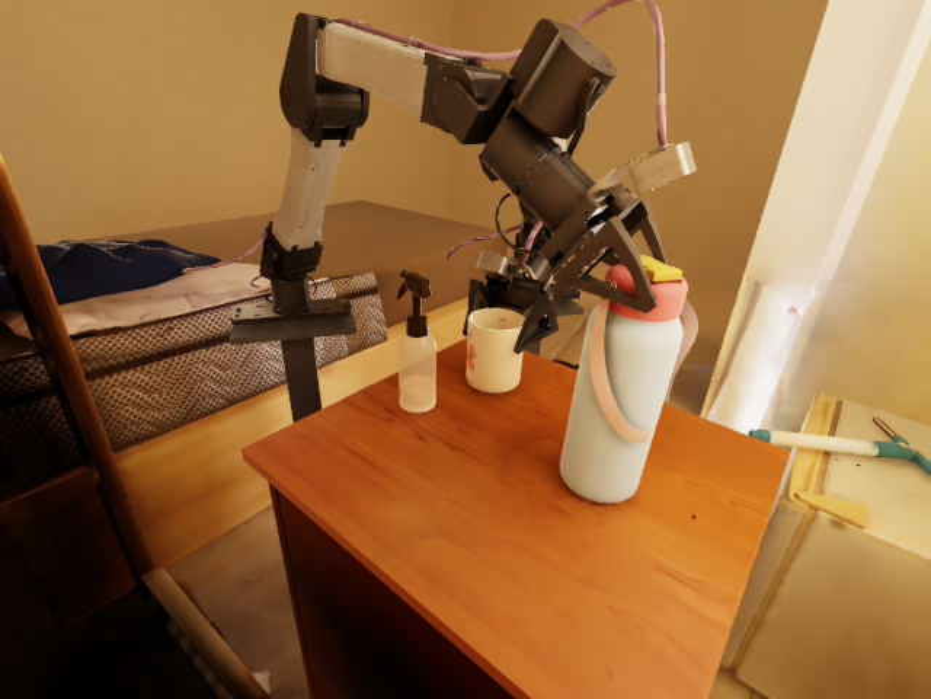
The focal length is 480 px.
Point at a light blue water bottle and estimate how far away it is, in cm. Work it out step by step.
Pixel: (624, 405)
Endpoints: (577, 375), (661, 408)
Size in the image = √((661 - 577)² + (408 - 375)²) = 90 px
Physical size ≈ 8.2 cm
Depth = focal length × physical size / size in the image = 480 × 8.2 / 90 = 43.7 cm
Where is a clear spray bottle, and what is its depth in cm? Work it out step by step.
Pixel: (412, 360)
Endpoints: (398, 372), (436, 372)
Size in the image = 436 - 398 = 38 px
Physical size ≈ 4.8 cm
Depth = focal length × physical size / size in the image = 480 × 4.8 / 38 = 60.6 cm
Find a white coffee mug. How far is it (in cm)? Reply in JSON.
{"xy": [490, 338], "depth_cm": 64.1}
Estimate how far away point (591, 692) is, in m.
0.336
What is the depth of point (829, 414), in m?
1.035
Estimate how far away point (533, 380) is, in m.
0.718
